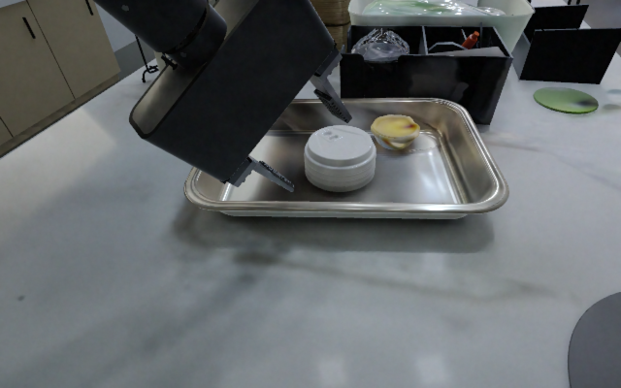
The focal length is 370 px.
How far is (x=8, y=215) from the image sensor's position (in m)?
0.455

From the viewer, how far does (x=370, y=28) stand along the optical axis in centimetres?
64.1

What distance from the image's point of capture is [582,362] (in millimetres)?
287

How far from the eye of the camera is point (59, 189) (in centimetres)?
49.1

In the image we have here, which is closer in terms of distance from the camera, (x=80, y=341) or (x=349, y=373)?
(x=349, y=373)

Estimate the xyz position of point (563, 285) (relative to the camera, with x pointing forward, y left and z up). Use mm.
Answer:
(344, -237, -86)

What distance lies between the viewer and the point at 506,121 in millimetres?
576

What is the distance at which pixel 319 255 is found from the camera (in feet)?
1.261

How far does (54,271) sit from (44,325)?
0.067 m

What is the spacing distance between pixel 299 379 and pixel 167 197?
288 millimetres

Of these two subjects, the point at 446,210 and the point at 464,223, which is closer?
the point at 446,210

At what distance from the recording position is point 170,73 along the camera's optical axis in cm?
25.2

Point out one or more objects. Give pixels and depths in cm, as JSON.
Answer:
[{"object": "white cup lid", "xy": [349, 156], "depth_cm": 43.7}, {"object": "yellow egg tart", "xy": [400, 131], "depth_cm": 51.9}, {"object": "green coaster", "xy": [573, 106], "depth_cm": 59.5}]

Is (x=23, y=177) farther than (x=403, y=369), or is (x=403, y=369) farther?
(x=23, y=177)

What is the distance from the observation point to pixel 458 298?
33.8cm

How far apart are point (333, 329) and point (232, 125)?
19.2cm

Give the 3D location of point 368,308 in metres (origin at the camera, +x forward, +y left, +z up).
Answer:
(0.334, -0.052, -0.105)

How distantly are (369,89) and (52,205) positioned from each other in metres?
0.481
